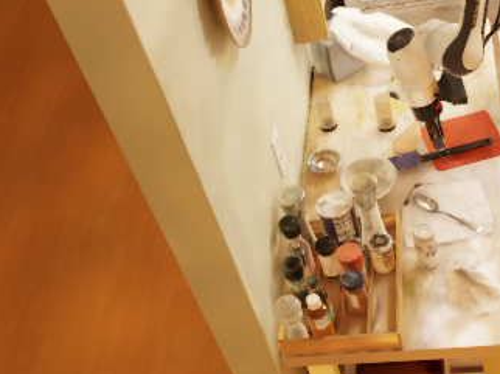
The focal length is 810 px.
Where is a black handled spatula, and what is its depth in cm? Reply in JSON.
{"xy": [410, 162], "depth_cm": 208.6}
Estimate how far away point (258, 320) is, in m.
1.648
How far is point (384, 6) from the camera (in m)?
2.696
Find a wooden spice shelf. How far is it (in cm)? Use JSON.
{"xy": [305, 20], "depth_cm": 219.2}
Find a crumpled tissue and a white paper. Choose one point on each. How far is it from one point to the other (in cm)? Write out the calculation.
Crumpled tissue: pixel (474, 290), depth: about 173.8 cm
White paper: pixel (466, 205), depth: about 194.9 cm
Difference in the image plane: about 19.3 cm
Depth difference = 194.9 - 173.8 = 21.1 cm
Distance = sqrt(difference in the image plane^2 + depth difference^2) = sqrt(19.3^2 + 21.1^2) = 28.6 cm
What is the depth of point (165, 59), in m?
1.251
